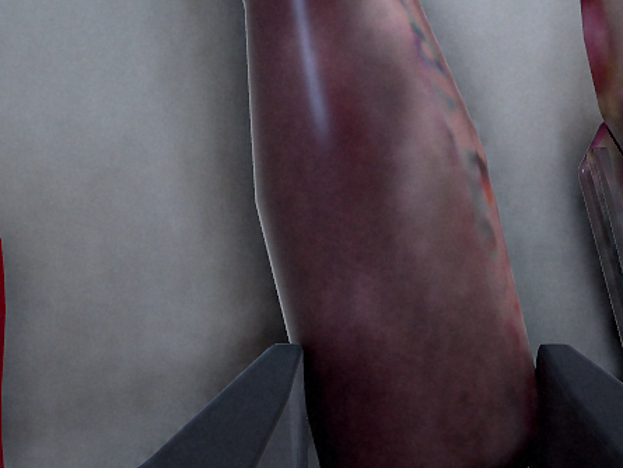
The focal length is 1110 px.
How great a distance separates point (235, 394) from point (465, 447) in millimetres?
22

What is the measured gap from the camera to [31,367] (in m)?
0.11

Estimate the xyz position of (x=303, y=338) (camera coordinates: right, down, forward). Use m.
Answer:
(-0.001, 0.009, 0.098)

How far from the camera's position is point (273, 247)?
0.328 ft

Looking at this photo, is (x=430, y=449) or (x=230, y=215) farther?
(x=230, y=215)

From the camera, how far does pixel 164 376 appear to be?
11.1 centimetres

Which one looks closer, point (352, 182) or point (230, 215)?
point (352, 182)

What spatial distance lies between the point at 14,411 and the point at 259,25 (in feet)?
0.14

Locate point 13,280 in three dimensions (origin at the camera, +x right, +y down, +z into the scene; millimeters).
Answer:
(-28, 5, 108)

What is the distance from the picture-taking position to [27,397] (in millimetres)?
107

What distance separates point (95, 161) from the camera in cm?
11.0

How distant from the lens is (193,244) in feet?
0.37

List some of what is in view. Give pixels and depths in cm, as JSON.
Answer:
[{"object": "reddish tool handle", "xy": [382, 86], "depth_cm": 9.4}]

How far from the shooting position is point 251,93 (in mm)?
101

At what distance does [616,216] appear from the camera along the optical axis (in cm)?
11.7

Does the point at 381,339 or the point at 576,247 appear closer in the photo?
the point at 381,339

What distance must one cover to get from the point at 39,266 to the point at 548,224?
2.15 inches

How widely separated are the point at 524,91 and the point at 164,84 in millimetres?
40
